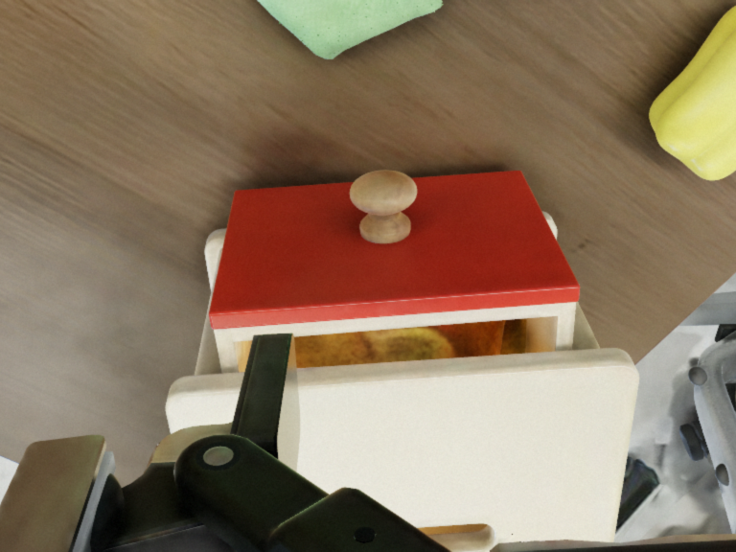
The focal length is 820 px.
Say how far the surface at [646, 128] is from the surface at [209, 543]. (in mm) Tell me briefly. It comes to 277 millimeters.
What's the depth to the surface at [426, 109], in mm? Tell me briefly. That's 324 millimeters.
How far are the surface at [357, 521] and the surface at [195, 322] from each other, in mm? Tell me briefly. Around 290 millimeters.
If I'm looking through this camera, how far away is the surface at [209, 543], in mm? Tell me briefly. 109 millimeters or so.
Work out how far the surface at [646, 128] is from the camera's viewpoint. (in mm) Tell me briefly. Somewhere near 333 millimeters.
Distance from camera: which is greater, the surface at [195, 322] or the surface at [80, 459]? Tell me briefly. My answer is the surface at [195, 322].
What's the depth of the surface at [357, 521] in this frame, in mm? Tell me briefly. I'd estimate 92 millimeters.
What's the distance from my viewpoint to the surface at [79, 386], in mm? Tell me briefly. 387 millimeters.
